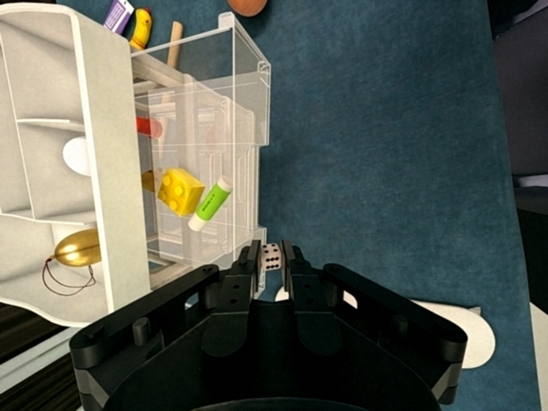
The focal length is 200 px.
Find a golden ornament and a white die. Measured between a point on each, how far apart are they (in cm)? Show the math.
Golden ornament: pixel (72, 255), depth ≈ 14.9 cm
White die: pixel (274, 252), depth ≈ 15.2 cm
Gap across the image ≈ 15.1 cm
Depth gap = 15.2 - 14.9 = 0.3 cm
Distance = √(gap across the image² + depth gap²) = √(15.1² + 0.3²) = 15.1 cm
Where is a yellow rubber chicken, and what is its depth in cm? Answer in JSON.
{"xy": [137, 42], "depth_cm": 36.0}
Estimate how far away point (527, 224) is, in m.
0.28
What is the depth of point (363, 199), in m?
0.27
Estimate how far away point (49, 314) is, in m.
0.15
